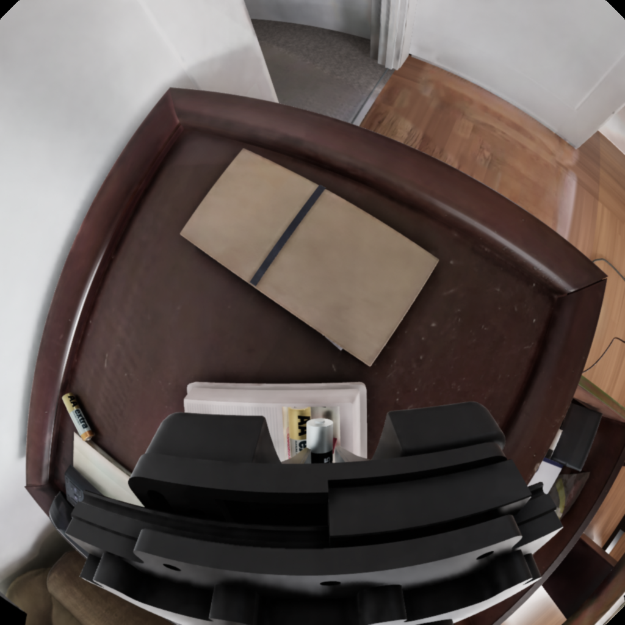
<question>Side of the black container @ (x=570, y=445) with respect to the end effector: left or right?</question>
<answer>right</answer>
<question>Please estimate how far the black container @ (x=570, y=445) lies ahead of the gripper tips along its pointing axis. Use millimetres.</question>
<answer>48 millimetres</answer>
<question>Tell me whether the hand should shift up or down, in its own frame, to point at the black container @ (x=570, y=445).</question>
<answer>down</answer>
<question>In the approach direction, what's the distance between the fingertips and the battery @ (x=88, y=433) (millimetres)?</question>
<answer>41 millimetres</answer>
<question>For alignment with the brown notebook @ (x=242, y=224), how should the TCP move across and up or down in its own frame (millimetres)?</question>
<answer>52 millimetres to the left and 108 millimetres up</answer>
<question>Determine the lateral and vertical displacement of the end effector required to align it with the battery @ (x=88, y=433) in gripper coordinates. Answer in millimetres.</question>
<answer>220 millimetres to the left and 61 millimetres down</answer>
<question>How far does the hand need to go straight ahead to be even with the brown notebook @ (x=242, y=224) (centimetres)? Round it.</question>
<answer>9 centimetres</answer>
